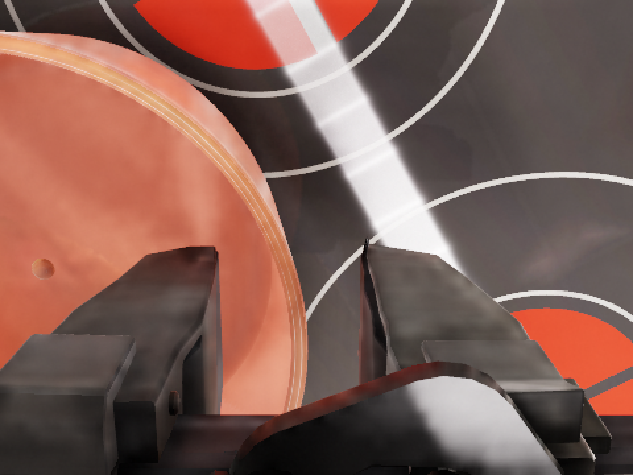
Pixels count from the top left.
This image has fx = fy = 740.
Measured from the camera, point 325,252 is 14 cm away.
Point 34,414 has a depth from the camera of 6 cm.
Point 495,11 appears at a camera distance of 13 cm.
